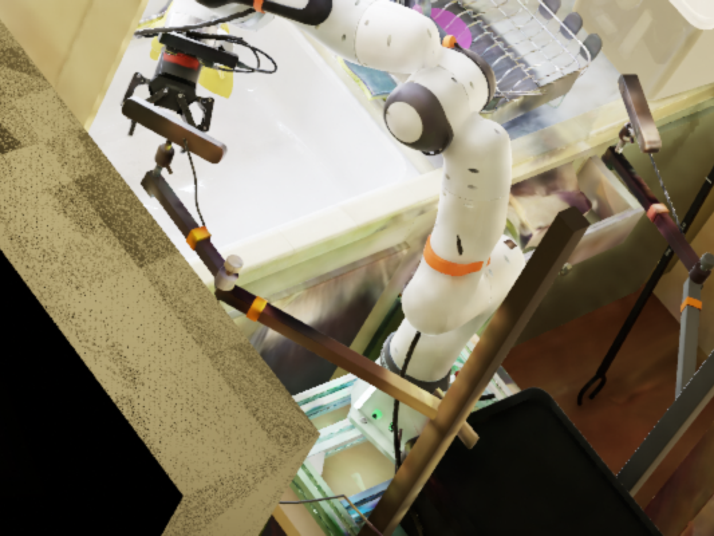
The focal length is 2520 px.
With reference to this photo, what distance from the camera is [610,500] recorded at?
4226mm

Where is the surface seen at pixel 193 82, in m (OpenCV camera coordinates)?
(-0.270, -0.306, 4.159)

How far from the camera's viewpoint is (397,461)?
13.704 ft

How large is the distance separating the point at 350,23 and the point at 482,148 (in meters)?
0.290

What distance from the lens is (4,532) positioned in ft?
7.345

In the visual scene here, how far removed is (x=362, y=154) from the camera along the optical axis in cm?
476.3

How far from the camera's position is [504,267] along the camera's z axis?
4120mm

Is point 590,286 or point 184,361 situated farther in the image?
point 590,286

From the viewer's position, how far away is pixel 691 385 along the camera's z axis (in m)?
4.151

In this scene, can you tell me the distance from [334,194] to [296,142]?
5.27 inches

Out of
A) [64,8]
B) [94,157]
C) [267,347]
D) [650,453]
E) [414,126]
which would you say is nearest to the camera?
[94,157]

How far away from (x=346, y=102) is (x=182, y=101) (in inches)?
26.30

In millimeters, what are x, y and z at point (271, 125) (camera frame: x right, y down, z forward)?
(-165, -275, 4857)

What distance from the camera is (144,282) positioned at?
2.232m

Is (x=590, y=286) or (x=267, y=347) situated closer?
(x=267, y=347)

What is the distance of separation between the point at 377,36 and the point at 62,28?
0.879 meters

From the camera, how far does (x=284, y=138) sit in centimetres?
484.7
